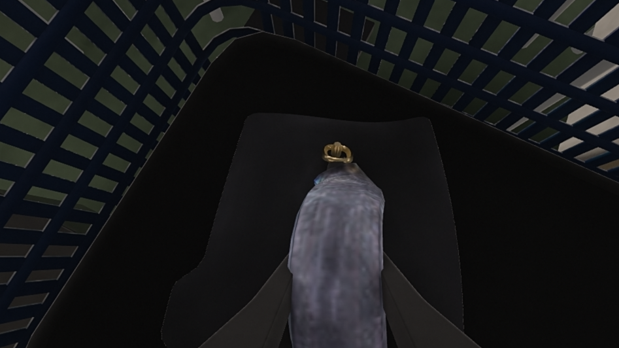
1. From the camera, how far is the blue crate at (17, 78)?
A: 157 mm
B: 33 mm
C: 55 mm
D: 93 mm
A: 157 mm
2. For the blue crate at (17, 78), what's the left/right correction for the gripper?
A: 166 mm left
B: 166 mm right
A: 166 mm left
